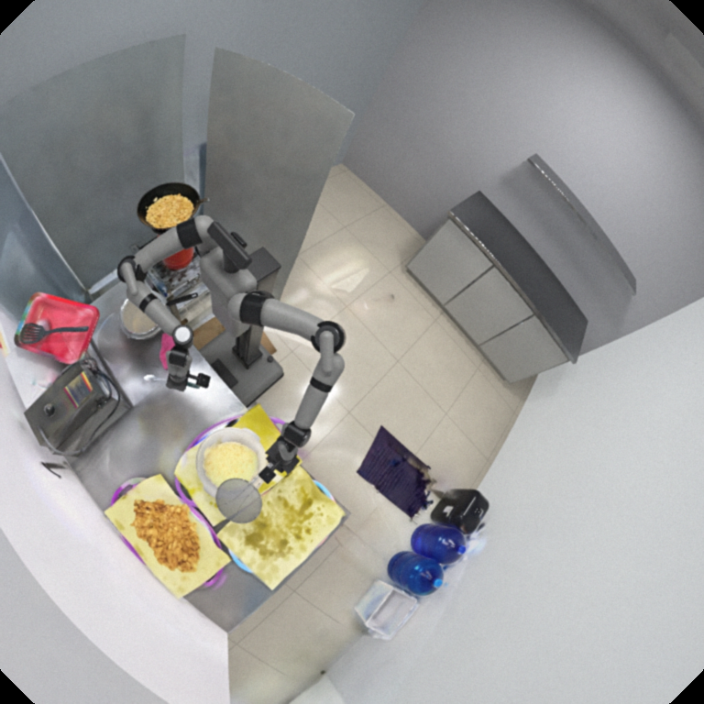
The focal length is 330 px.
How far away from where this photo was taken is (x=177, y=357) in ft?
2.84

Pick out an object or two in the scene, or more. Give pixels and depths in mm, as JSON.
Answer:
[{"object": "pale yellow crumbly food", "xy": [233, 462], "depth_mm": 1140}, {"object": "blue water jug", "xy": [408, 568], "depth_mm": 1773}, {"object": "oil-stained yellow paper sheet", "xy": [277, 528], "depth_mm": 1170}, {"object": "clear plastic bin", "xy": [377, 608], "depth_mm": 1631}, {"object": "dark purple mat", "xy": [401, 468], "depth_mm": 2296}]

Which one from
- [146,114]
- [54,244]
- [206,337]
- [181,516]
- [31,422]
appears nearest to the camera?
[31,422]

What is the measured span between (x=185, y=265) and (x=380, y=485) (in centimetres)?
196.5

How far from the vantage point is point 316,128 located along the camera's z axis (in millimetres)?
1039

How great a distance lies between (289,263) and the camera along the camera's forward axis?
1.78 metres

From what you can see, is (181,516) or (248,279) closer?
(248,279)

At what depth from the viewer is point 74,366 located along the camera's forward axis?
80.2 centimetres

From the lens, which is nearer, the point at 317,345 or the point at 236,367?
the point at 317,345

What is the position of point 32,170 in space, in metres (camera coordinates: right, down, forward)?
(-1.467, -0.836, 0.806)

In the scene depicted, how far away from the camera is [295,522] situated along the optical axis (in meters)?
1.21

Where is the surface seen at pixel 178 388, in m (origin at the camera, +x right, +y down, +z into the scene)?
(-0.560, 0.117, 0.948)

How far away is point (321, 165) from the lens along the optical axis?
1.16 metres

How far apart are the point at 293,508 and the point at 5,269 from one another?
1836mm

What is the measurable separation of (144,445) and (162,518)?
12.02 inches

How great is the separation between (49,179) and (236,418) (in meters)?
1.52

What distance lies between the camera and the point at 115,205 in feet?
4.75

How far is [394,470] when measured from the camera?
2.27 meters
